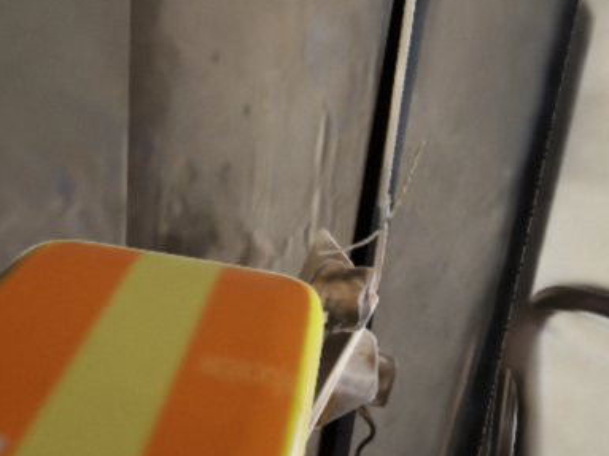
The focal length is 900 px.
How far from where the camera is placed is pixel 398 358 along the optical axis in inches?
35.30

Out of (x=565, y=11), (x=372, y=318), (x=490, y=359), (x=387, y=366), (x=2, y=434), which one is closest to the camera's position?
(x=2, y=434)

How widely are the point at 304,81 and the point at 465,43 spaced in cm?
20.9

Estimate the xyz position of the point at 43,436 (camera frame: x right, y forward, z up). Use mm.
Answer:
(-48, 164, -39)

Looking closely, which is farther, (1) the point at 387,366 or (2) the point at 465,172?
(2) the point at 465,172

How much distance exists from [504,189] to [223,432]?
802 mm

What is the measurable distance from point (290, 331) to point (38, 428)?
0.065m

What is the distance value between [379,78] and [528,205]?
0.391 m

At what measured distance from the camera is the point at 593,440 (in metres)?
0.957

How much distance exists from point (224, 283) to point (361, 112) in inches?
18.40

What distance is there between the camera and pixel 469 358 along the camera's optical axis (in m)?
1.049

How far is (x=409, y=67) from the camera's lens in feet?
2.230

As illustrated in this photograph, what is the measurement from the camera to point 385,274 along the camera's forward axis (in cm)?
80.7

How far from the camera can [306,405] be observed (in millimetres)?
188

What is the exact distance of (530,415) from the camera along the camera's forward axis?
100.2 centimetres

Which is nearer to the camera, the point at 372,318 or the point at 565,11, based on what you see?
the point at 372,318

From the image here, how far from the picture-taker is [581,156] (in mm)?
881

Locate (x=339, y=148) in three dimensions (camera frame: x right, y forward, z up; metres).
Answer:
(0.026, 0.672, 0.059)

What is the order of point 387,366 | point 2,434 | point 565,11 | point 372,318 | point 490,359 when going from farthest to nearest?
point 490,359
point 565,11
point 372,318
point 387,366
point 2,434

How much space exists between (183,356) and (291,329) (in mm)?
29

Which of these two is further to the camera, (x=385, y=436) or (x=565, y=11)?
(x=385, y=436)

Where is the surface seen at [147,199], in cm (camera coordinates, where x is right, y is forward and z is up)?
(-9.4, 53.2, 1.7)

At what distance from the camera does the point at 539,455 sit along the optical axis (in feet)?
3.306
